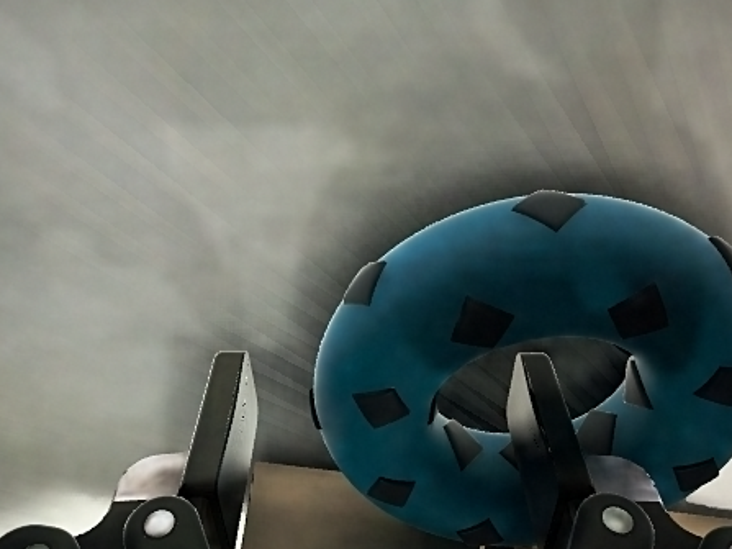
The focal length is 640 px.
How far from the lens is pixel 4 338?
0.152 m

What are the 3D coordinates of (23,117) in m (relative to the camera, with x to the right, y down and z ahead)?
(-0.064, -0.029, 0.120)

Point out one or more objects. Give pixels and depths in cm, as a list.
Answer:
- blue ring (474, 295): 11.0 cm

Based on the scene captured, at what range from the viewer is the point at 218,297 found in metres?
0.145

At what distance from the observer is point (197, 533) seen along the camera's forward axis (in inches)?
3.97

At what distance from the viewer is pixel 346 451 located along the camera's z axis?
0.444 ft

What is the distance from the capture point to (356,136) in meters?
0.122

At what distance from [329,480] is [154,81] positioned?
0.370 ft

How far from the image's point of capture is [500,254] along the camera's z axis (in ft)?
0.359

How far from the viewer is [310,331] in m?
0.151

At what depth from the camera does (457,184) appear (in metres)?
0.128

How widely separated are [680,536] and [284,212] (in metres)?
0.093

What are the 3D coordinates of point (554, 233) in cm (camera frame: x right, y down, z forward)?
(3.2, -0.7, 10.9)

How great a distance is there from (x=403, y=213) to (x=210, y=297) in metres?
0.048

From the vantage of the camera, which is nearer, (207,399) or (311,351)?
(207,399)

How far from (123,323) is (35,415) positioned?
0.145 ft

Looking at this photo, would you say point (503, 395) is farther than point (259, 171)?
Yes
